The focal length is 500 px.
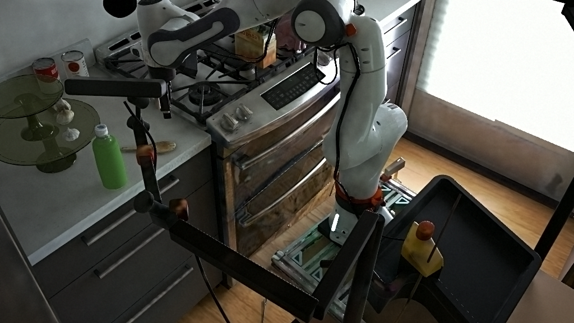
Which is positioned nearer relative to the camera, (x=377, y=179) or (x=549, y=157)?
(x=377, y=179)

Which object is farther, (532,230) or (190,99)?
(532,230)

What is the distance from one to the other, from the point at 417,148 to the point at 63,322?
2.154 metres

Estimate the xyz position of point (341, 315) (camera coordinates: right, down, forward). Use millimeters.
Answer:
(139, 397, 1293)

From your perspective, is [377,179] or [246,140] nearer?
[377,179]

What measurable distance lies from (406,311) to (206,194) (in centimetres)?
80.3

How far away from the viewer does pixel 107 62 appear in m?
1.841

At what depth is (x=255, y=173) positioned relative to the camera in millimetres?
1897

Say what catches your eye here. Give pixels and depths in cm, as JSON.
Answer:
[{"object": "green glass cake stand", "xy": [28, 102], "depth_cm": 134.5}, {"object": "green bottle", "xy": [112, 153], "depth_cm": 133.9}, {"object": "white can", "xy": [74, 59], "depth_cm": 173.1}, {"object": "wooden spoon", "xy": [163, 145], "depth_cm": 156.4}]

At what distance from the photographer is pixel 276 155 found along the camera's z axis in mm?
1963

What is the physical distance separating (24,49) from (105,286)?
0.836 meters

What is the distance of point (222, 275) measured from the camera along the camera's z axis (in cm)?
219.5

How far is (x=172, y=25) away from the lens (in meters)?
1.238

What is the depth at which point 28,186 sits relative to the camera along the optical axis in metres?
1.429

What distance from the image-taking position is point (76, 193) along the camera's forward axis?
141.3 cm

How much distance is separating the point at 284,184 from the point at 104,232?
891 mm

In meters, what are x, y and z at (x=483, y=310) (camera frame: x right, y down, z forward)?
(0.456, 0.345, 1.167)

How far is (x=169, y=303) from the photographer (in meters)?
1.928
